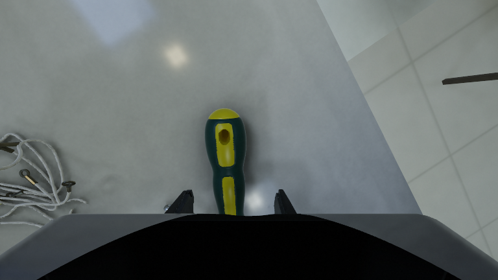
1. Report the distance the white wire at (48, 172) lies ahead of the fingertips along the gripper's heading. Answer in m.
0.027 metres.
2. Report the distance the point at (223, 166) lies ahead of the fingertips along the gripper's heading. Answer in m.
0.022 metres.
3. Report the distance the point at (32, 195) lies ahead of the fingertips along the gripper's heading. Answer in m.
0.018 metres.
4. Report the distance the point at (224, 159) lies ahead of the fingertips along the gripper's heading. Answer in m.
0.023 metres.
5. Please say whether the white wire at (48, 172) lies to the right of the robot's hand.
No.
6. In which lateral direction, left or right, does the point at (32, 195) sit relative to the gripper?
Left.
